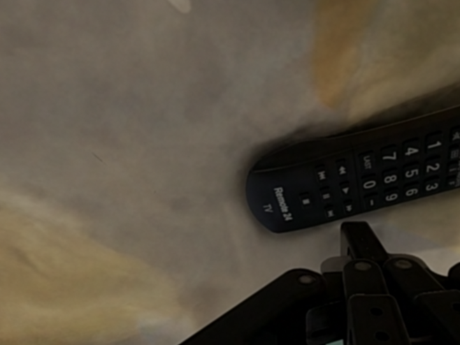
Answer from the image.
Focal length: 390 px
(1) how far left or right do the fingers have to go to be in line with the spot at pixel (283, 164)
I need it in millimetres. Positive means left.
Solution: 29
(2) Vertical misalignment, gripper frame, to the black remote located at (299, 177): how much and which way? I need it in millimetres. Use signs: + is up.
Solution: 21
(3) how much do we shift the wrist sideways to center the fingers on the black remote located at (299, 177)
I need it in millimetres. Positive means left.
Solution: 21
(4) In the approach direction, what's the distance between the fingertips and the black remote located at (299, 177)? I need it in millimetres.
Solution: 28
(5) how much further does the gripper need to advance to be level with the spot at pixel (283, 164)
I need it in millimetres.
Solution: 26
